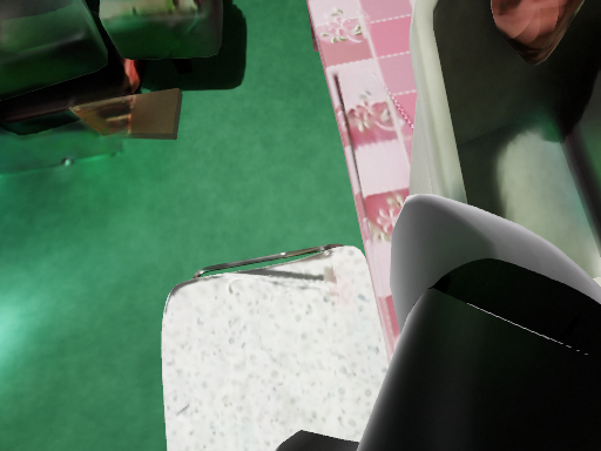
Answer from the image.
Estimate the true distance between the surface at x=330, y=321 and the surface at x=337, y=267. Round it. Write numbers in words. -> eight centimetres
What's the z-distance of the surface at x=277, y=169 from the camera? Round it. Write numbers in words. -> one hundred fifty-seven centimetres
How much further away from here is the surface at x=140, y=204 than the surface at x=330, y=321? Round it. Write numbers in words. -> eighty-eight centimetres
